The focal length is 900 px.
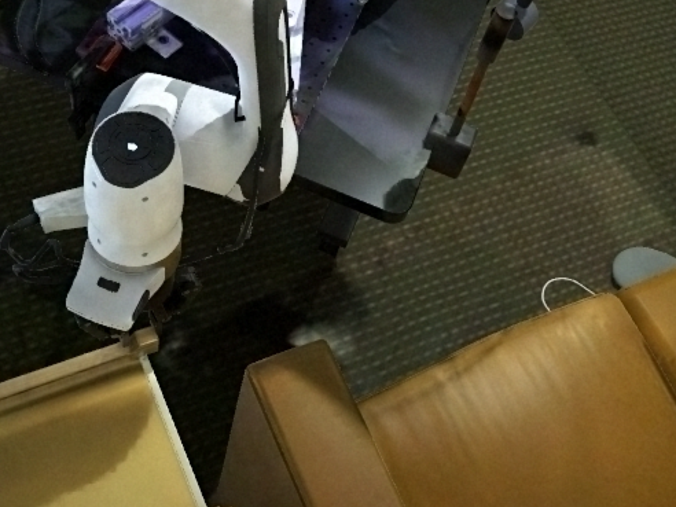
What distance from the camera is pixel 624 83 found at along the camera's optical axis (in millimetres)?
2373

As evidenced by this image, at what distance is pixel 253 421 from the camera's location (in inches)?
44.27

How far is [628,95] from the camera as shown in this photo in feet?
7.722

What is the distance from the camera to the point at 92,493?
97.8 centimetres

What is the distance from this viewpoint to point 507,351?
4.603 ft

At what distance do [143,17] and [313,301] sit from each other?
0.851 meters

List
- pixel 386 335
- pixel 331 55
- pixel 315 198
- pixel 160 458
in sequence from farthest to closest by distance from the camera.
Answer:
pixel 315 198 → pixel 386 335 → pixel 331 55 → pixel 160 458

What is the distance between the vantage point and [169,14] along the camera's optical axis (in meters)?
1.222

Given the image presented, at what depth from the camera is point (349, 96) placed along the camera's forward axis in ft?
4.078

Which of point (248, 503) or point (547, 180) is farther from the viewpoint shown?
point (547, 180)

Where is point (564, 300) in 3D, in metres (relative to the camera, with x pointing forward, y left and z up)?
(2.005, -0.505, -0.105)

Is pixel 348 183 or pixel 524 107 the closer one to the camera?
pixel 348 183

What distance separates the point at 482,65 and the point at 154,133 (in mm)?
465

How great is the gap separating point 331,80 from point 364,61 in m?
0.064

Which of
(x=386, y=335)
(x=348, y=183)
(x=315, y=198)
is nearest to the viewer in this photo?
(x=348, y=183)

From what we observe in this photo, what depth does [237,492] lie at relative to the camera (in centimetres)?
140.6

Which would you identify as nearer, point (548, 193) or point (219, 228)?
point (219, 228)

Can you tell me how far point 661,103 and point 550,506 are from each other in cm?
142.3

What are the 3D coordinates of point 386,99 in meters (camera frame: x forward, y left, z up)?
(1.252, -0.068, 0.215)

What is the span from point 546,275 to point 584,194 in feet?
0.874

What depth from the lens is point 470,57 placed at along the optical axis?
2318 millimetres

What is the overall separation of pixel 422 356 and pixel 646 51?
3.851 ft

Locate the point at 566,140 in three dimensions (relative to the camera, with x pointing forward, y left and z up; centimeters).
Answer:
(223.6, -57.3, 28.2)
